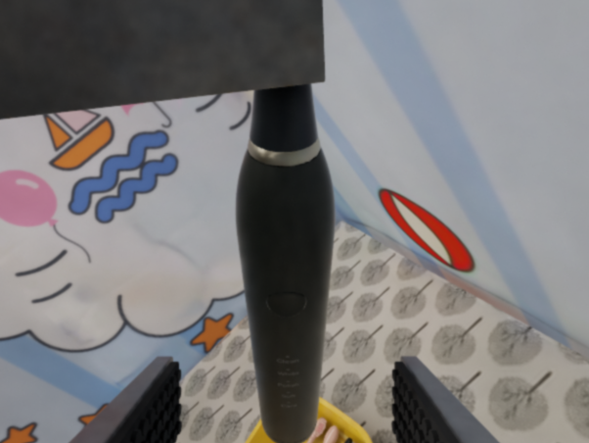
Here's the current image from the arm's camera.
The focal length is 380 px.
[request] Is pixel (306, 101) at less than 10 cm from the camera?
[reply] Yes
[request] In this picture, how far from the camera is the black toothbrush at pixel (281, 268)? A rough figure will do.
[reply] 9 cm
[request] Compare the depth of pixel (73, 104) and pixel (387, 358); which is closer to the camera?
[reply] Pixel (73, 104)
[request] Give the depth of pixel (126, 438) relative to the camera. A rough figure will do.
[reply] 7 cm
